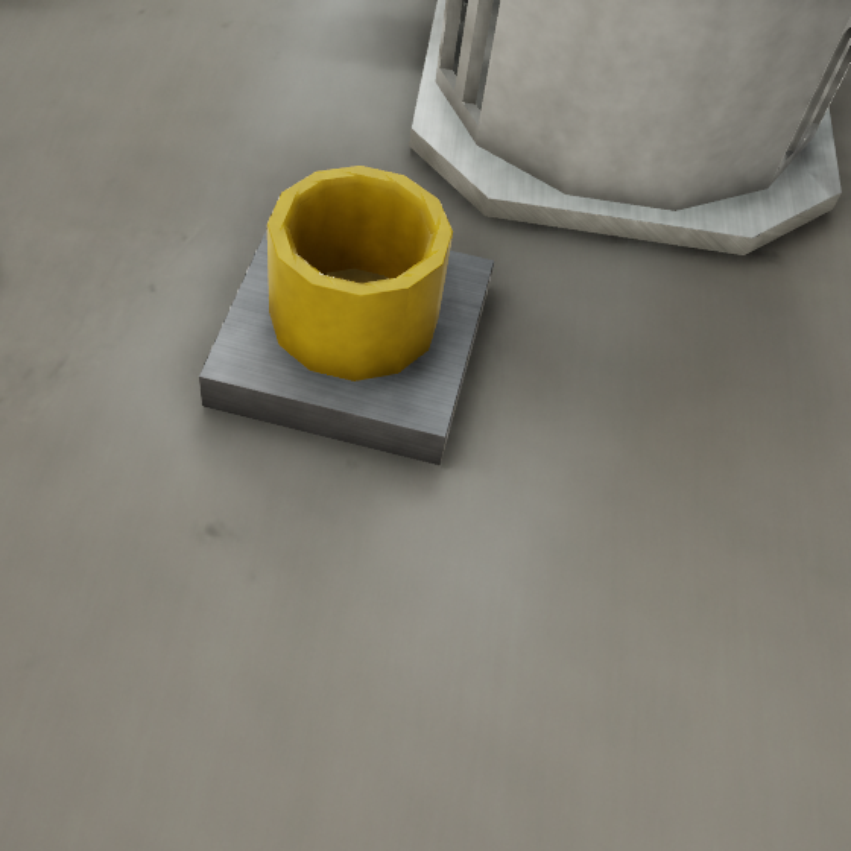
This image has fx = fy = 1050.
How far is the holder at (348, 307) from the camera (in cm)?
25.6
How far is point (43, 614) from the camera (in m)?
0.23
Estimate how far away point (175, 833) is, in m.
0.21
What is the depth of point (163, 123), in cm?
32.6
